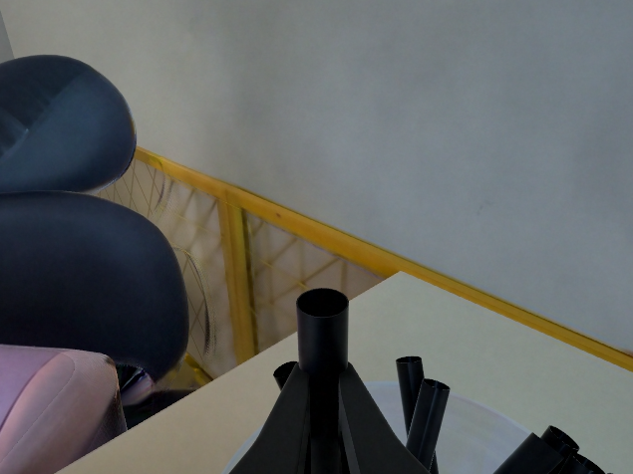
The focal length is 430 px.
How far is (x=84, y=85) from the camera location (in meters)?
0.62

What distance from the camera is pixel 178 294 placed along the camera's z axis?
29.58 inches

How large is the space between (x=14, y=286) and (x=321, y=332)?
598 millimetres

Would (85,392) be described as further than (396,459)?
Yes

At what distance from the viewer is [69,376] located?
16.16 inches

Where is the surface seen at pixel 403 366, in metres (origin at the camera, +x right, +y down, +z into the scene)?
(0.037, 0.056, 0.185)

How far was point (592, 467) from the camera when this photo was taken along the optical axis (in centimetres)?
15.1

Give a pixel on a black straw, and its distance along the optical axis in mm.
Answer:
(425, 429), 171 mm

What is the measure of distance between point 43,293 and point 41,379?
0.21 meters

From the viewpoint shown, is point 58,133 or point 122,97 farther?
point 122,97

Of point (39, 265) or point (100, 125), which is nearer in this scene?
point (39, 265)

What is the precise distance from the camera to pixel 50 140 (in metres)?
0.60

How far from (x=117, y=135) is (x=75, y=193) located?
0.406 ft

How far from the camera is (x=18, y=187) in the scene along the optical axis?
59.2 cm

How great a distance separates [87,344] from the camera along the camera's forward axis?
63.7 cm

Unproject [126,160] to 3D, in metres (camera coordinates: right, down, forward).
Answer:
(-0.309, -0.124, 0.700)

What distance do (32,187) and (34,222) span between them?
0.08m

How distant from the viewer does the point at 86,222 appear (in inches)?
23.60
